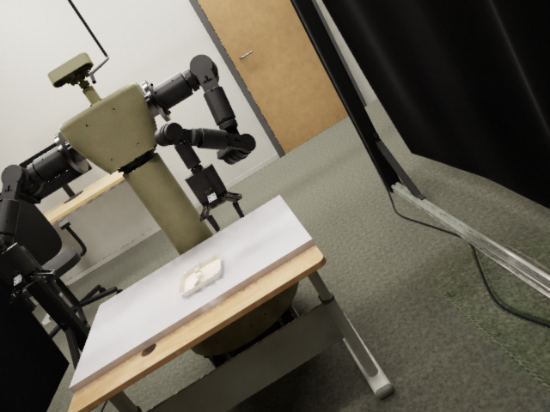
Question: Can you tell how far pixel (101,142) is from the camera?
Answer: 1.65 m

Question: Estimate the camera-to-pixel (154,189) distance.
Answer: 1.75 m

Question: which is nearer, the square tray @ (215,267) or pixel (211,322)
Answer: Pixel (211,322)

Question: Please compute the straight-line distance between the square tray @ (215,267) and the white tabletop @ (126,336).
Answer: 0.34 m

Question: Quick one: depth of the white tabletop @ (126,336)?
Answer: 1.43 m

